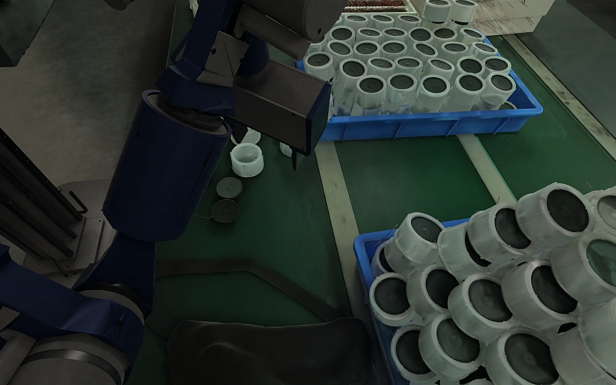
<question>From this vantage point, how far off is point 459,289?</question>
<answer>37.9cm.</answer>
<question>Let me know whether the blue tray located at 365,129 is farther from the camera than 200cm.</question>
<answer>No.</answer>
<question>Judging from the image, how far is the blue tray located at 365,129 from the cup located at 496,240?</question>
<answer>44.2cm.</answer>
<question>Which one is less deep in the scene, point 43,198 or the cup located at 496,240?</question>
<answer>The cup located at 496,240.</answer>
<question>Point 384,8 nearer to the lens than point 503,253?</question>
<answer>No.</answer>
